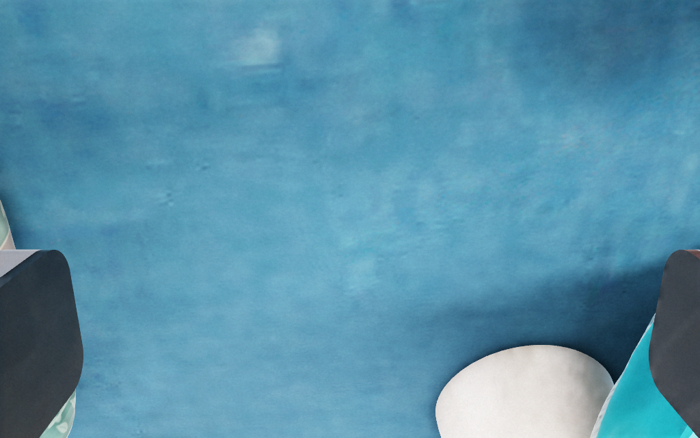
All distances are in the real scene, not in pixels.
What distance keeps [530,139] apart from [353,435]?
0.245 meters

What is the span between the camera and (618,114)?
0.234 m

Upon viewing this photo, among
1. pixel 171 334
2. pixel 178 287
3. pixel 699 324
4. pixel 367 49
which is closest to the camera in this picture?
pixel 699 324

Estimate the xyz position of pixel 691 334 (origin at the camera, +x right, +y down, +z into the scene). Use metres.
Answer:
(0.045, 0.015, 0.076)

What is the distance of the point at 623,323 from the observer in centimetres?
31.7

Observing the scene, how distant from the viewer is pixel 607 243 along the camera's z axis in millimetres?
279

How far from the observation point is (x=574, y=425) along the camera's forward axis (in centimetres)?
30.9

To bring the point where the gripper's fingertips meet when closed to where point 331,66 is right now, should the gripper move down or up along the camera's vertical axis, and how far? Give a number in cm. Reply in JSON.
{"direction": "up", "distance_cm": 7.0}

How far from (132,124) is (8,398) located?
0.610 ft

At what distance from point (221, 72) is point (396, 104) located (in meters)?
0.070

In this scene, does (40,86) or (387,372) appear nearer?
(40,86)

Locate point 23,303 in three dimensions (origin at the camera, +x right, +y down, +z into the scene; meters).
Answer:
(-0.040, 0.010, 0.071)

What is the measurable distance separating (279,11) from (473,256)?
0.489 feet

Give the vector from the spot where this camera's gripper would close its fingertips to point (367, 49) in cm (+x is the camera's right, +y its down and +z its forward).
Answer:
(0.4, -7.5, 12.7)

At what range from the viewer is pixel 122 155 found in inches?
9.69

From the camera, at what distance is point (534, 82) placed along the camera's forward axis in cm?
22.5

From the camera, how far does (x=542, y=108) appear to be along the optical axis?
0.233 meters

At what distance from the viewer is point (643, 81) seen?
0.225m

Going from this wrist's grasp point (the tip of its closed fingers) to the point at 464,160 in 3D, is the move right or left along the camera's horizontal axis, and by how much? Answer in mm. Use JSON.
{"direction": "right", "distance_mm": 47}

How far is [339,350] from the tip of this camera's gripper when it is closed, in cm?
25.0

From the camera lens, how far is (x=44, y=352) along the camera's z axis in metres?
0.075

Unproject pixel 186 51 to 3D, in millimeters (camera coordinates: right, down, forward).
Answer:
(-62, -63, 217)

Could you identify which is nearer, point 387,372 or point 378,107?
point 378,107

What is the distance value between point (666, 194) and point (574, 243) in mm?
46

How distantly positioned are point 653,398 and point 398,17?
182mm

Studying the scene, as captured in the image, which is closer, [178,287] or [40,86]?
[40,86]

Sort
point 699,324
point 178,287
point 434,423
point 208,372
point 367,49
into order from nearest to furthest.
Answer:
1. point 699,324
2. point 367,49
3. point 178,287
4. point 208,372
5. point 434,423
